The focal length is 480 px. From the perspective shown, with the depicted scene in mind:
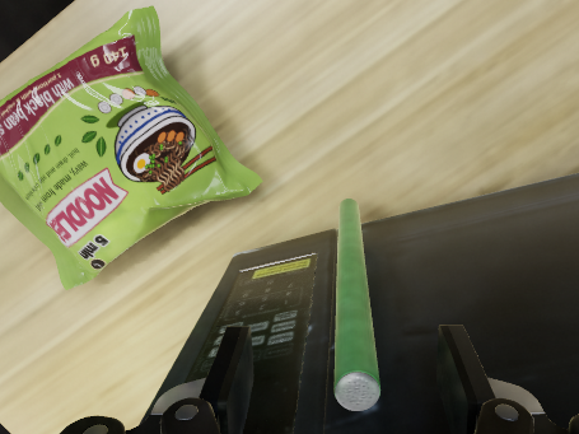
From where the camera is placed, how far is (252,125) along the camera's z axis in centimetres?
37.3

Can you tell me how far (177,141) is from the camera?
1.069ft

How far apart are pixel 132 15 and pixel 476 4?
0.238 metres

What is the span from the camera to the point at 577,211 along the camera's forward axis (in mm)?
282

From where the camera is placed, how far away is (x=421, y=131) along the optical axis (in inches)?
14.15

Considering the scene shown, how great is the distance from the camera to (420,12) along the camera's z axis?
333mm

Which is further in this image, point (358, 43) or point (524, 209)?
point (358, 43)

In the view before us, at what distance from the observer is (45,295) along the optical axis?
17.29 inches

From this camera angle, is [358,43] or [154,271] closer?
[358,43]

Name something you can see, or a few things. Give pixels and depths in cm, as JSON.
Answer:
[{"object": "green noodle packet", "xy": [111, 164], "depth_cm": 33.8}]

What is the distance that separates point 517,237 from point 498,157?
0.107 metres

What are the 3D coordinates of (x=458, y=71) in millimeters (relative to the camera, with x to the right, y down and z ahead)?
(130, -110, 343)

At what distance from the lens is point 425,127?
0.358 m

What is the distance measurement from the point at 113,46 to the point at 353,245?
19.8cm

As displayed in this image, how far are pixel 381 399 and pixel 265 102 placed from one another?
24.8cm

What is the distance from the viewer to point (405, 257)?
11.56 inches

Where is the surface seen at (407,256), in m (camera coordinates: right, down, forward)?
(0.076, 0.024, 0.294)
